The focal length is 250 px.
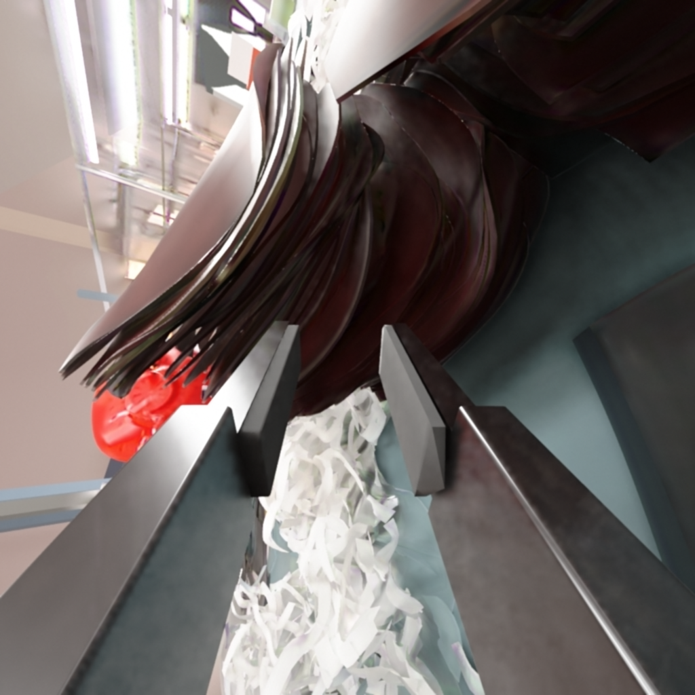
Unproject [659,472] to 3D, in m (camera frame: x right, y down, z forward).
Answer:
(0.156, 0.062, 0.126)

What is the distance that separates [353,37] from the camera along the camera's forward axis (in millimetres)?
113

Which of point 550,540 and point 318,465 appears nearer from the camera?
point 550,540

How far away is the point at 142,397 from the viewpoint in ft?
2.932

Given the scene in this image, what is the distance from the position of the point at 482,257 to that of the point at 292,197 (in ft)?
0.431

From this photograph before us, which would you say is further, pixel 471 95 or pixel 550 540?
pixel 471 95

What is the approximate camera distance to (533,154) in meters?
0.179

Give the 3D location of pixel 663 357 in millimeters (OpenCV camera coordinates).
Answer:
(159, 5, 127)

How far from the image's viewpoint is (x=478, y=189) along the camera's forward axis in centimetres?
16.2

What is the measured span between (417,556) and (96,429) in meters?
1.151

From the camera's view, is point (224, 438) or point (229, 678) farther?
point (229, 678)

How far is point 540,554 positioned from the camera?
2.1 centimetres

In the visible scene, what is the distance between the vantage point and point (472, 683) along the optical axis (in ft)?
0.604

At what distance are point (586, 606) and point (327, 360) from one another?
163mm

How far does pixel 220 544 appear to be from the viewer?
3.0 centimetres

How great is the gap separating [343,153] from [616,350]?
0.190 metres

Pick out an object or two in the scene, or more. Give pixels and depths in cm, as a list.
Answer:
- narrow white strip (468,670): 19.0 cm

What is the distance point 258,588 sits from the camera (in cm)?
36.4
